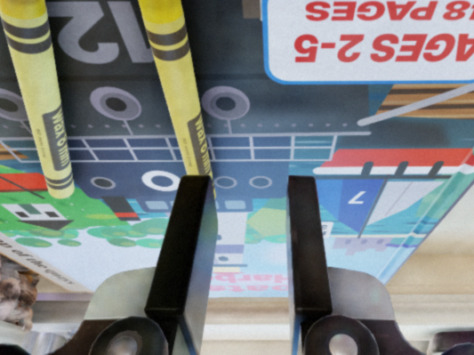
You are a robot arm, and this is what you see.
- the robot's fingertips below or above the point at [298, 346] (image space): above
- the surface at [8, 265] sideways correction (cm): left by 18
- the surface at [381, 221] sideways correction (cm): right by 6
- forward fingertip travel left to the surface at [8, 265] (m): 0.08
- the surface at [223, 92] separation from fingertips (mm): 30
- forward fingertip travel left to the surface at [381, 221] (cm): 4
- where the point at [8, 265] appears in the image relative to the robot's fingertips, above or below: below
